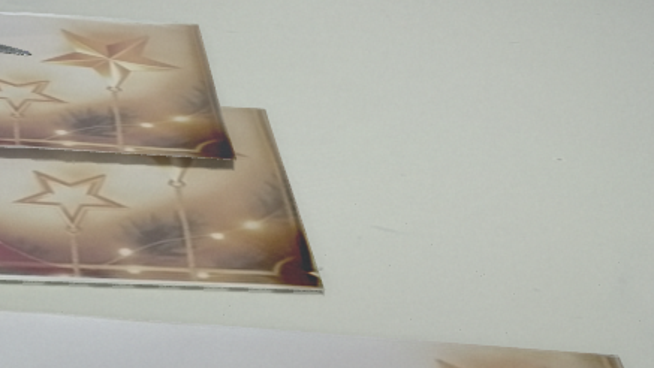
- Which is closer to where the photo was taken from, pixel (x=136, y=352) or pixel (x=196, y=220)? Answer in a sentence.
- Of pixel (x=136, y=352) and pixel (x=196, y=220), the camera is closer to pixel (x=136, y=352).
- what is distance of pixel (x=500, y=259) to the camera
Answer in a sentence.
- Judging by eye, pixel (x=500, y=259) is 119.1 centimeters from the camera.
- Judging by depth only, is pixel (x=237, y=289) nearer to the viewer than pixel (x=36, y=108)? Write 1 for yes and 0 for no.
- 1
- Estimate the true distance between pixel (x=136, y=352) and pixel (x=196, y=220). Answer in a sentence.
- Between pixel (x=136, y=352) and pixel (x=196, y=220), the distance is 17.8 centimeters.
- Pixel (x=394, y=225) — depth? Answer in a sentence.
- Pixel (x=394, y=225) lies at roughly 121.4 centimeters from the camera.
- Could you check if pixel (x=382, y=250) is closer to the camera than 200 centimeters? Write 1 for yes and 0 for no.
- 1
